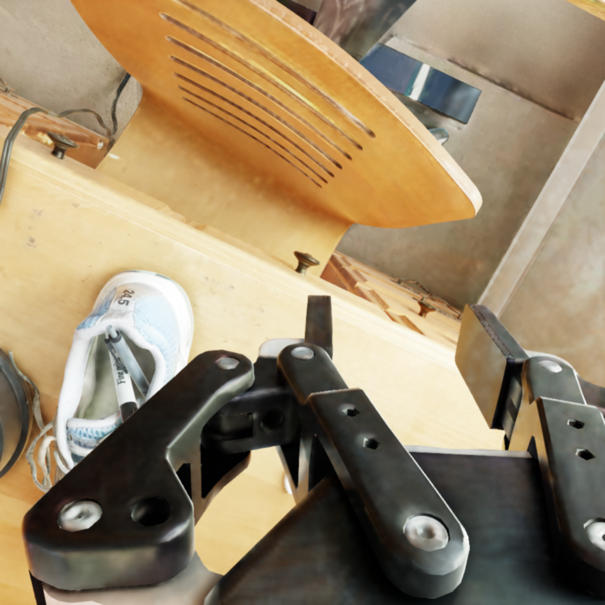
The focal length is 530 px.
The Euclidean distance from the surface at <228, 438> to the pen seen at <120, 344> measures 27 cm.
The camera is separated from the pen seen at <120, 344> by 36 cm.
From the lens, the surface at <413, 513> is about 7 cm away.
